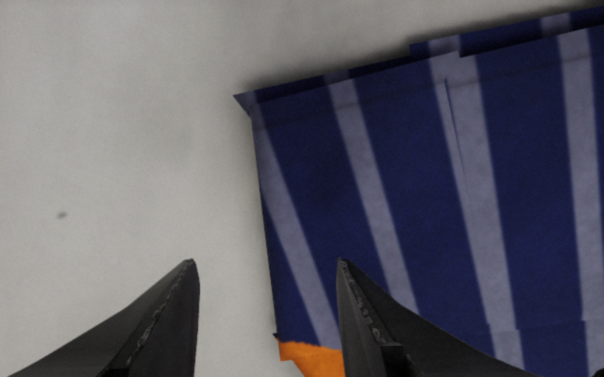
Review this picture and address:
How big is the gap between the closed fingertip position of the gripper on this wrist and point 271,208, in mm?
29

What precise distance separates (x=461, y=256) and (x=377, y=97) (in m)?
0.05

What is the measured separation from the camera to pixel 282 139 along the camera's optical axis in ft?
0.52

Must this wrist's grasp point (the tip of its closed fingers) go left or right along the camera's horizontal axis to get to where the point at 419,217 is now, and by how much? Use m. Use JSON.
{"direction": "right", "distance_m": 0.041}

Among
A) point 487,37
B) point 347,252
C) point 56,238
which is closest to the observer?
point 487,37

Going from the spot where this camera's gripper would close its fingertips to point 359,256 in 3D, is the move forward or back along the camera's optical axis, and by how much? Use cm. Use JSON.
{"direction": "forward", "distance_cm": 3.2}

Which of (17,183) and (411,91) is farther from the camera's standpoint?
(17,183)

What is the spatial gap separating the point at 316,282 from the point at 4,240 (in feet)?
0.34

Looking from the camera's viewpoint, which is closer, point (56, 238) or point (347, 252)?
point (347, 252)

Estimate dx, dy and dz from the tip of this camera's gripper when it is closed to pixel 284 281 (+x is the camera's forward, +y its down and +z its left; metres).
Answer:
(0.039, 0.013, -0.004)

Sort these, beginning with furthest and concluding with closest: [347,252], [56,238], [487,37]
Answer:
[56,238] → [347,252] → [487,37]

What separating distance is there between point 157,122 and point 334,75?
0.05 meters

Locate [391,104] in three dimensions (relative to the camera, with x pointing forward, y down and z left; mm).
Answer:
(150, -21, -22)

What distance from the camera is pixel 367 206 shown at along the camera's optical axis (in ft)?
0.54

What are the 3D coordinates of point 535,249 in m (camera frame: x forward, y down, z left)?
(0.166, 0.017, -0.065)

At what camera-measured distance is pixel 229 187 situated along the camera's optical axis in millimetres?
178

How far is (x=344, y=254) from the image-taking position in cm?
17.4

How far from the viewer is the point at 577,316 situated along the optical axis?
0.578 feet

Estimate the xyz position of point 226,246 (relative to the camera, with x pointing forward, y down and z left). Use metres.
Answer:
(0.188, 0.018, 0.024)

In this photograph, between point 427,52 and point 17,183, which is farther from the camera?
point 17,183

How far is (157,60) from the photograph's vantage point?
162 millimetres

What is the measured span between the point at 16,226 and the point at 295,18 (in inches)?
4.50

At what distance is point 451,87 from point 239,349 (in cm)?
11.7

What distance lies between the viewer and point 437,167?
6.18 inches

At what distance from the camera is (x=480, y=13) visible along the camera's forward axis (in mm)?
147

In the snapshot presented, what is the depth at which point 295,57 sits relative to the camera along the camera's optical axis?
15.7 centimetres

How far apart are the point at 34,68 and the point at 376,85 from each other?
0.10 m
